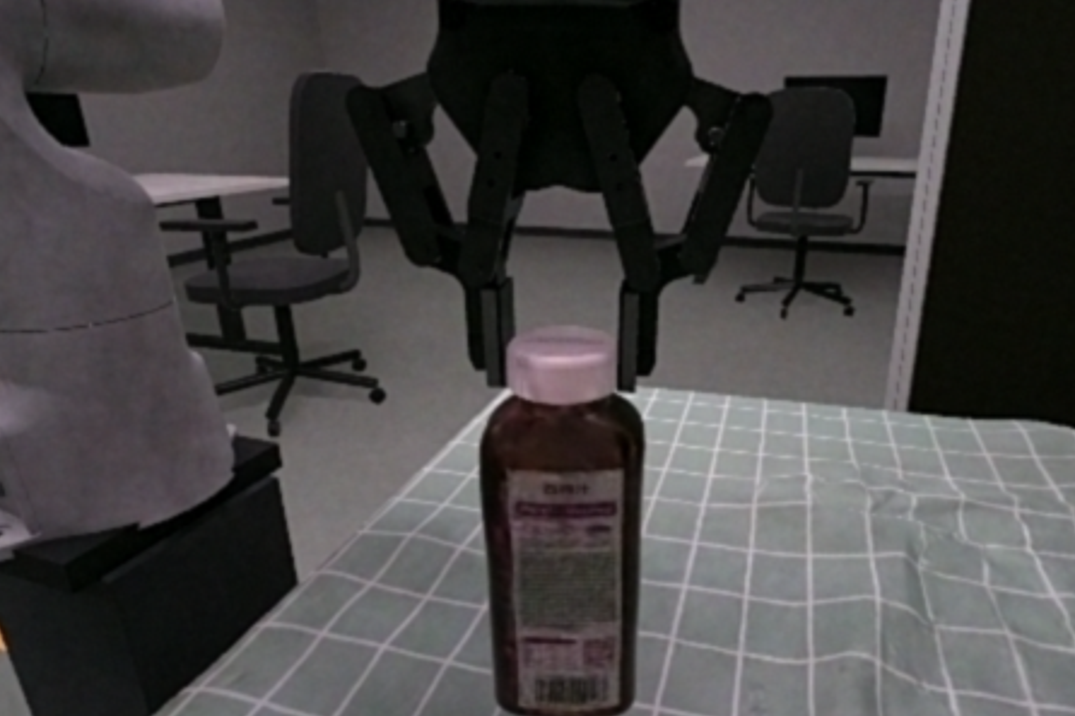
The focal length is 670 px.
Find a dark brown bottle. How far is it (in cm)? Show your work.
Pixel: (570, 649)
Edges: (486, 556), (640, 556)
Span in the image = 640 - 486 = 154 px
Actual span ≈ 5.9 cm
Depth = focal length · actual span / span in the image = 670 · 5.9 / 154 = 25.7 cm
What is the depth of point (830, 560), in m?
0.444
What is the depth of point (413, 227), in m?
0.223
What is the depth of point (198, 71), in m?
0.472
